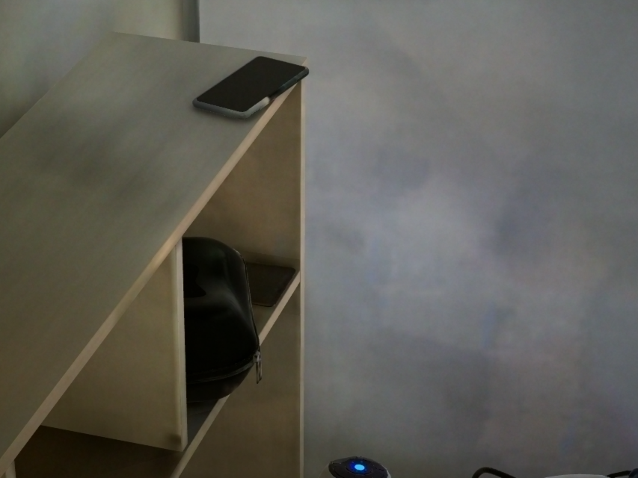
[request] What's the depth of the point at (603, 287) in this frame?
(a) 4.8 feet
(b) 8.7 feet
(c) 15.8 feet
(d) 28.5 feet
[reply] b
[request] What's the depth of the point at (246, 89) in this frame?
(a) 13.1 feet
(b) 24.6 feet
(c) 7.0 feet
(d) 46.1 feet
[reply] c
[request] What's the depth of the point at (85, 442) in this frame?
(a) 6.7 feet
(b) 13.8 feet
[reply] a
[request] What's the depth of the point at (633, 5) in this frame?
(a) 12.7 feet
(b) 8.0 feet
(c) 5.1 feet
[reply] b
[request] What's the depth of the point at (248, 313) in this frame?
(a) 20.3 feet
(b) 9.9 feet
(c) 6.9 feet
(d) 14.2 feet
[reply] c
